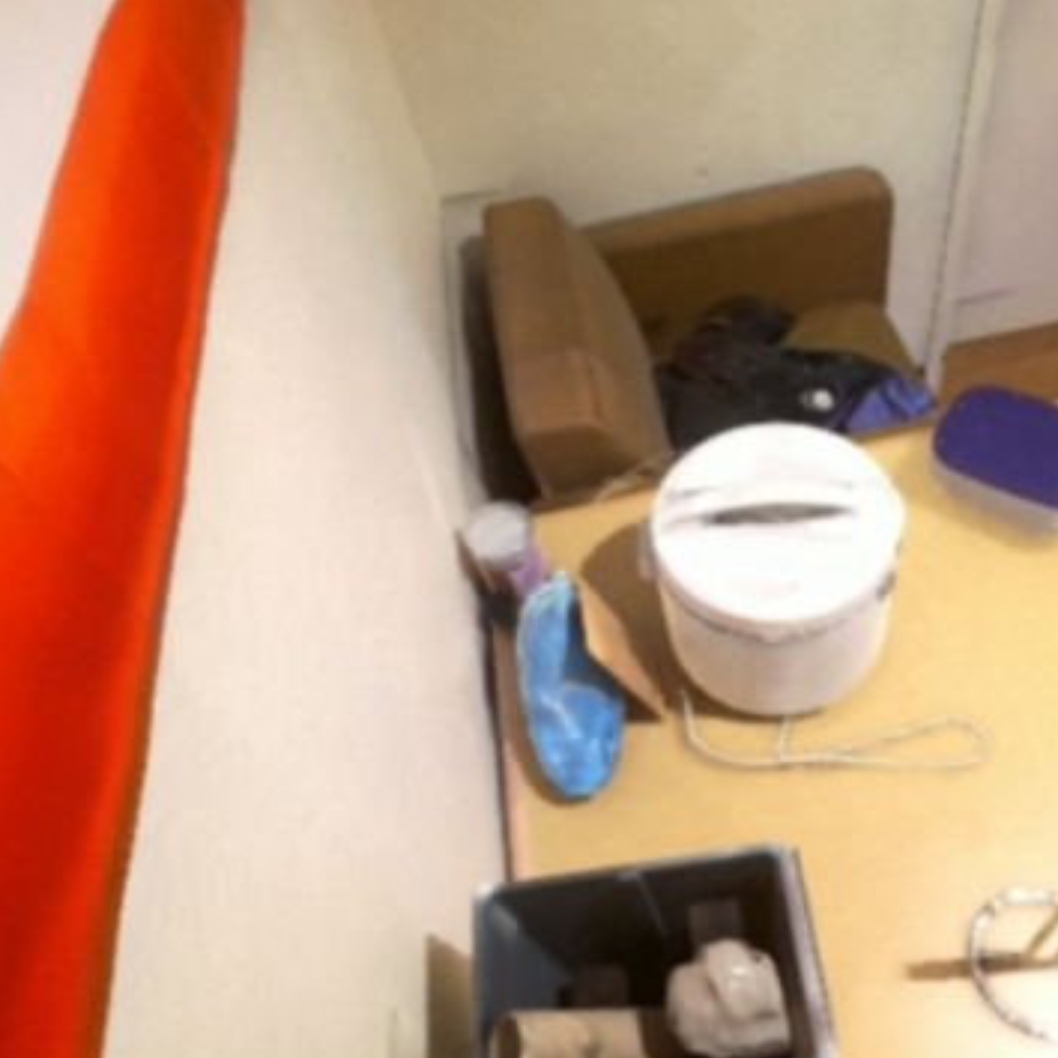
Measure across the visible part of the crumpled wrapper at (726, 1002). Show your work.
Real span ≈ 7.6 cm
Edges: (666, 1016), (782, 990)
Span in pixels = sqrt((782 - 666)^2 + (1016 - 990)^2) = 119 px
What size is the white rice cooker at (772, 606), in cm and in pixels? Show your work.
Real span ≈ 32.0 cm
Edges: (772, 425), (772, 713)
Span in pixels = 713 - 425 = 288 px
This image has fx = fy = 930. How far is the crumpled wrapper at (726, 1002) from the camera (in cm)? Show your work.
Depth = focal length * real span / span in pixels = 930 * 7.6 / 119 = 59.4 cm
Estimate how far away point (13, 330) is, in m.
0.375
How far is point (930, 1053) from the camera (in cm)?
88.3
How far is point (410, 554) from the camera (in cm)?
95.6
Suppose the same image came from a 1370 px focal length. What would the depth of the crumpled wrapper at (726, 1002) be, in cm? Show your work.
Depth = focal length * real span / span in pixels = 1370 * 7.6 / 119 = 87.5 cm
